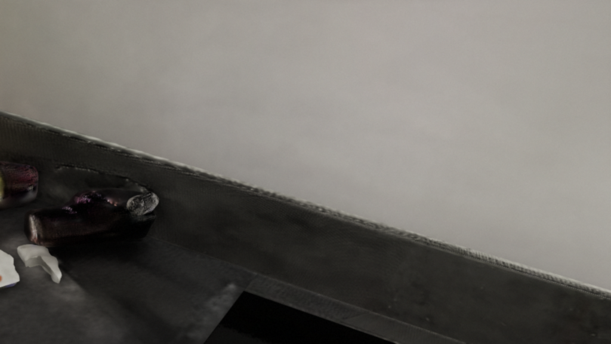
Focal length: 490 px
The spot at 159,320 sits 468 millimeters from the camera.
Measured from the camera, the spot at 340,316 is 529 millimeters away.
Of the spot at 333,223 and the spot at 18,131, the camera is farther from the spot at 18,131.
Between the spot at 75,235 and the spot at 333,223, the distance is 284 millimeters.
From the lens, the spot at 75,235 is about 536 millimeters away.
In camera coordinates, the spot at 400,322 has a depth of 540 millimeters.
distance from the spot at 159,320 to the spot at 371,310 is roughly 228 millimeters
